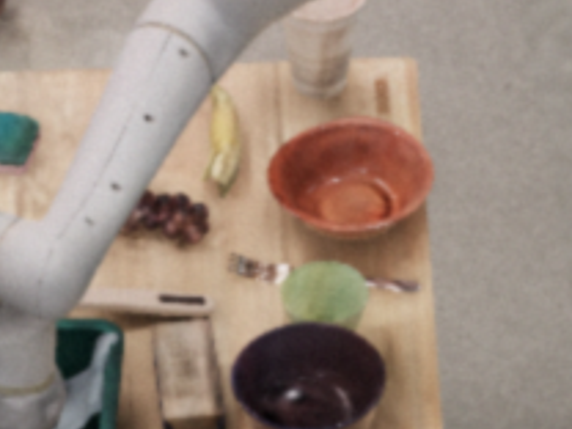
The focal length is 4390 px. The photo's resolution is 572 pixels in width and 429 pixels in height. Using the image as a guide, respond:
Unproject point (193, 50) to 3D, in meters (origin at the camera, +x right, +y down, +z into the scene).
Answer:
(-0.083, -0.147, 3.948)

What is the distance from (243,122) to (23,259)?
2.393ft

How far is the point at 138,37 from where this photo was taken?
12.981 feet

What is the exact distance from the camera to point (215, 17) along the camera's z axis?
3969 mm

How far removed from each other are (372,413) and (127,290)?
0.302 metres

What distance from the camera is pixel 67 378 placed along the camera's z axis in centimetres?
418.5

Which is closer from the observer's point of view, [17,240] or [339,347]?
[17,240]

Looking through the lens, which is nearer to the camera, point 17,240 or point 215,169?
point 17,240

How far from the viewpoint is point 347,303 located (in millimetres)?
4239

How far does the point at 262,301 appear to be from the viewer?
4281 mm

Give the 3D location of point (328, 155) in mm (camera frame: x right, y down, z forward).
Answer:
(43, -59, 4394)

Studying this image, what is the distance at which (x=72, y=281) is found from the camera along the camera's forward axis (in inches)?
149.07

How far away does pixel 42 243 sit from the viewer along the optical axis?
3780 millimetres

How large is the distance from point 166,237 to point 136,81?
0.439 metres

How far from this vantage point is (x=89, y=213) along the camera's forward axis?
382.2 cm

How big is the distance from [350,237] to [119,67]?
46.5cm

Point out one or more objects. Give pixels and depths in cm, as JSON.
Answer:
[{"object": "orange-red bowl", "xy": [334, 171], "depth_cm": 440.0}, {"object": "eraser", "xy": [193, 345], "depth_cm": 417.7}, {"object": "green cup", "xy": [303, 298], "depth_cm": 423.9}, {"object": "dish brush", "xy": [136, 301], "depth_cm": 424.7}, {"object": "dark purple bowl", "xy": [320, 380], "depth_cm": 418.2}]
